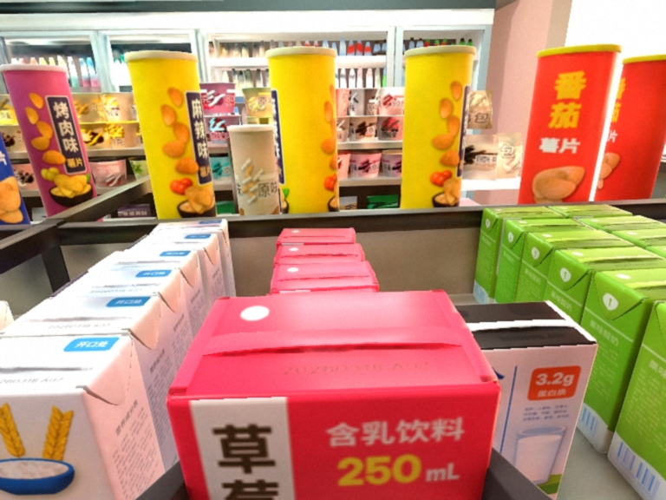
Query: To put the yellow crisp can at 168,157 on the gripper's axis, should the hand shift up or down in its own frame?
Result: up
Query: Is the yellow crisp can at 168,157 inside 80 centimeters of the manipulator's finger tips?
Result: yes
